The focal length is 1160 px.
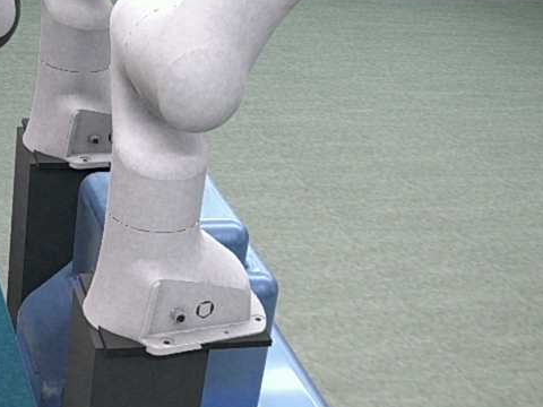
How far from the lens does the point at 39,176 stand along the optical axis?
1.766m

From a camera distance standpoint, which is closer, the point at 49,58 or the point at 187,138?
the point at 187,138

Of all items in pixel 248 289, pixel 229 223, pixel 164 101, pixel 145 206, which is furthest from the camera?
pixel 229 223

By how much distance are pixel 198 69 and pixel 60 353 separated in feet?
2.073

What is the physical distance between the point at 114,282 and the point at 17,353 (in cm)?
13.8

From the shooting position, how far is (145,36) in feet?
3.983

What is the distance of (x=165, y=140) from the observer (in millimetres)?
1294

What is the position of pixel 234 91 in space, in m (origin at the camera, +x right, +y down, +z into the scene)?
(-0.037, -0.114, 1.185)

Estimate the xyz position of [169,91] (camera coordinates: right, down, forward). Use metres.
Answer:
(-0.102, -0.113, 1.164)

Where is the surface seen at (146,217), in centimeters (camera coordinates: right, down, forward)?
(-14.0, 1.6, 130.1)

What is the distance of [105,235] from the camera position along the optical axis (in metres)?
1.348

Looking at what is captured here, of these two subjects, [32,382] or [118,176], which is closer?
[118,176]

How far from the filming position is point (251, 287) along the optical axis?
1.630 m

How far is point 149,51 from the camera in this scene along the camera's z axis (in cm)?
119.1

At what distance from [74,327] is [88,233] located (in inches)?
8.46

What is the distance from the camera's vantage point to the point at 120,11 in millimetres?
1294

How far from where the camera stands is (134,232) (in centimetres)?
131.2

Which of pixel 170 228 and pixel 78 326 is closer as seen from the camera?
pixel 170 228

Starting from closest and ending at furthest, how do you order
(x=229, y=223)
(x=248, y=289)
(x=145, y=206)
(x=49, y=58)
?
(x=145, y=206) → (x=248, y=289) → (x=229, y=223) → (x=49, y=58)

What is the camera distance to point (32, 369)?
1666 millimetres

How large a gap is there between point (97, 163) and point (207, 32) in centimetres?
63.1

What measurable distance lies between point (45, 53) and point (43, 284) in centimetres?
35.3

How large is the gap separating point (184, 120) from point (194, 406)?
413 mm
